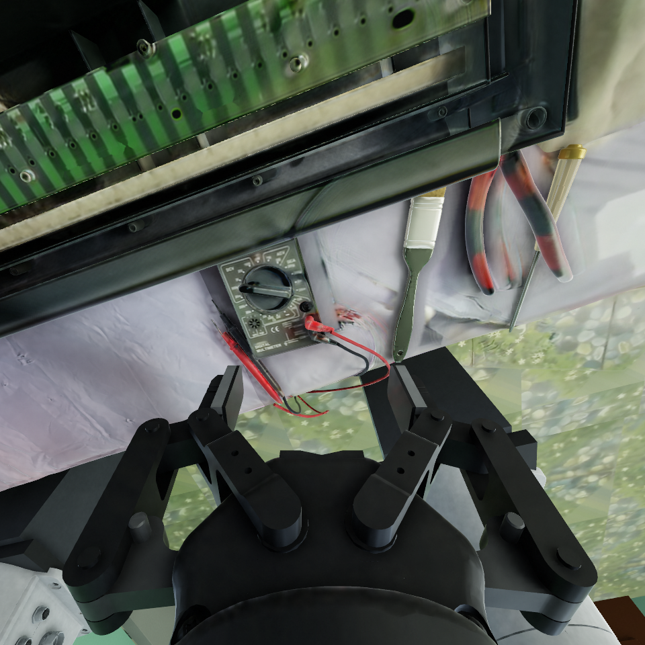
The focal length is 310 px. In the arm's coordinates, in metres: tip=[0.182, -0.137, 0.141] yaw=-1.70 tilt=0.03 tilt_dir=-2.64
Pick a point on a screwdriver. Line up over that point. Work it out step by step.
Screwdriver: at (574, 156)
Spot straight below the gripper: (310, 314)
Error right in the picture ≈ 0.176 m
Error up in the picture ≈ 0.115 m
Picture right, in the arm's axes = (cos(yaw), sin(yaw)) = (cos(-1.70), sin(-1.70)) = (-0.129, -0.992)
Picture up, in the arm's axes = (-sin(yaw), cos(yaw)) = (0.992, -0.129)
Move = error right * picture right + error up * picture up = 0.176 * (-0.129, -0.992) + 0.115 * (0.992, -0.129) = (0.091, -0.189) m
Target = tip + move = (0.182, -0.137) + (0.091, -0.189) = (0.273, -0.326) m
Distance to move = sqrt(0.091^2 + (-0.189)^2) = 0.210 m
Lined up before the move (within 0.02 m)? 0.210 >= 0.02, so no
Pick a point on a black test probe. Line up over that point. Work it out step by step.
Black test probe: at (225, 319)
Spot straight below the gripper: (310, 314)
Error right in the picture ≈ -0.072 m
Error up in the picture ≈ -0.009 m
Picture right, in the arm's axes = (cos(yaw), sin(yaw)) = (cos(-1.70), sin(-1.70)) = (-0.129, -0.992)
Picture up, in the arm's axes = (-sin(yaw), cos(yaw)) = (0.992, -0.129)
Move = error right * picture right + error up * picture up = -0.072 * (-0.129, -0.992) + (-0.009) * (0.992, -0.129) = (0.000, 0.073) m
Target = tip + move = (0.182, -0.137) + (0.000, 0.073) = (0.182, -0.064) m
Distance to move = sqrt(0.000^2 + 0.073^2) = 0.073 m
Lined up before the move (within 0.02 m)? 0.073 >= 0.02, so no
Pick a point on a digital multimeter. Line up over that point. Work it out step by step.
Digital multimeter: at (261, 302)
Spot straight below the gripper: (310, 314)
Error right in the picture ≈ -0.040 m
Error up in the picture ≈ 0.011 m
Picture right, in the arm's axes = (cos(yaw), sin(yaw)) = (cos(-1.70), sin(-1.70)) = (-0.129, -0.992)
Picture up, in the arm's axes = (-sin(yaw), cos(yaw)) = (0.992, -0.129)
Move = error right * picture right + error up * picture up = -0.040 * (-0.129, -0.992) + 0.011 * (0.992, -0.129) = (0.016, 0.038) m
Target = tip + move = (0.182, -0.137) + (0.016, 0.038) = (0.198, -0.099) m
Distance to move = sqrt(0.016^2 + 0.038^2) = 0.041 m
Lined up before the move (within 0.02 m)? 0.041 >= 0.02, so no
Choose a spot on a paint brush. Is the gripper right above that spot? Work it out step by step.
Paint brush: at (419, 215)
Spot straight below the gripper: (310, 314)
Error right in the picture ≈ 0.080 m
Error up in the picture ≈ 0.076 m
Picture right, in the arm's axes = (cos(yaw), sin(yaw)) = (cos(-1.70), sin(-1.70)) = (-0.129, -0.992)
Picture up, in the arm's axes = (-sin(yaw), cos(yaw)) = (0.992, -0.129)
Move = error right * picture right + error up * picture up = 0.080 * (-0.129, -0.992) + 0.076 * (0.992, -0.129) = (0.065, -0.089) m
Target = tip + move = (0.182, -0.137) + (0.065, -0.089) = (0.247, -0.226) m
Distance to move = sqrt(0.065^2 + (-0.089)^2) = 0.110 m
Lined up (within 0.02 m)? 0.110 >= 0.02, so no
